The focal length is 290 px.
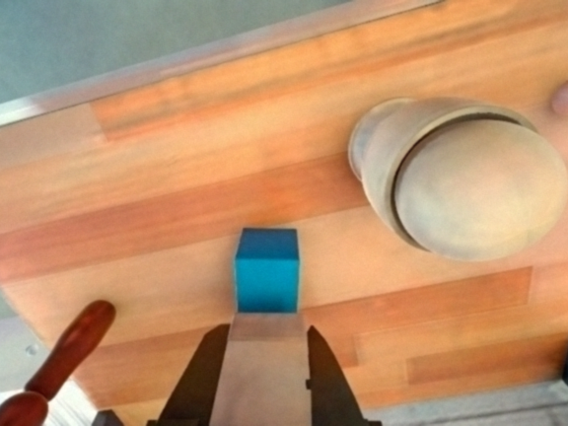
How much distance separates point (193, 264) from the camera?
163mm

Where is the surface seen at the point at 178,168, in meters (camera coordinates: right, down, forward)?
(-0.051, -0.022, 0.139)

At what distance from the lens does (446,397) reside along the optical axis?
213 mm

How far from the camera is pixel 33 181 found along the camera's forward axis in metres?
0.141

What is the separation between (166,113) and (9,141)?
0.249 ft

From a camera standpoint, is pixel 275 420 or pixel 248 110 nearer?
pixel 275 420

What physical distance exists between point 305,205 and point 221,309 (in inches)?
3.35

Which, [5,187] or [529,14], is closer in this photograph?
[529,14]

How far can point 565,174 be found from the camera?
6.7 cm

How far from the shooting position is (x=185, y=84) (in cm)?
12.3

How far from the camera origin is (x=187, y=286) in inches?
6.65

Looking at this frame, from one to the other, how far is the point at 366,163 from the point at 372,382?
0.584ft

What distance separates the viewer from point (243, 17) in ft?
1.851

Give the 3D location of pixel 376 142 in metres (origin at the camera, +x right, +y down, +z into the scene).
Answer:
(0.030, -0.023, 0.094)

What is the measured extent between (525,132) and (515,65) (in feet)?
0.256

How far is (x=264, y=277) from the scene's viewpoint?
0.424 feet

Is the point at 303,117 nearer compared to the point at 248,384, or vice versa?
the point at 248,384

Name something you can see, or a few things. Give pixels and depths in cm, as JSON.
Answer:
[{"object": "dark red wooden skittle", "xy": [75, 352], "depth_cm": 14.2}, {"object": "wooden egg", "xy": [507, 200], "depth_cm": 6.4}]
